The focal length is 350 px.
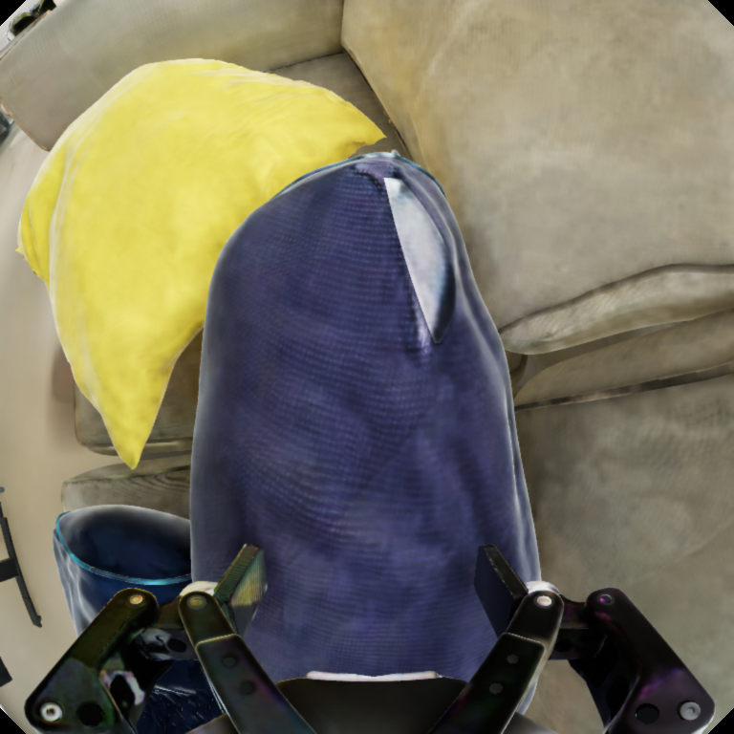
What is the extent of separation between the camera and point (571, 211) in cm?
17.3

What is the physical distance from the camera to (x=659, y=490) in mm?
123

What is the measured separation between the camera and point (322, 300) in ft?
0.500

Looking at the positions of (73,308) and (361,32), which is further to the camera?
(361,32)

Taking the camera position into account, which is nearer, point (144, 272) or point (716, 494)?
point (716, 494)

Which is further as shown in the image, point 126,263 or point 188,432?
point 188,432

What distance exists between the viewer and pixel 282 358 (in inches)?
5.85

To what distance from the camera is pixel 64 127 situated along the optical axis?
12.24 inches

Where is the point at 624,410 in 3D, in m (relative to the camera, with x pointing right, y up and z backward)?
(0.149, -0.025, -0.160)

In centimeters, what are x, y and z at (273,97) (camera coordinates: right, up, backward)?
(-7.9, 22.8, -22.1)

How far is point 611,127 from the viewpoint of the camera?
11.9cm

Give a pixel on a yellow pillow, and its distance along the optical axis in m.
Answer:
[198,147], 0.200 m

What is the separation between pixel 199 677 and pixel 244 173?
0.366 metres

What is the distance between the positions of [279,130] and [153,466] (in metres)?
0.387

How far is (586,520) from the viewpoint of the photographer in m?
0.168

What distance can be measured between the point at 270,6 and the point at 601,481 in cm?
62.3

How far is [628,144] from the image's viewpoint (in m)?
0.116

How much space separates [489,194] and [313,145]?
0.148 metres
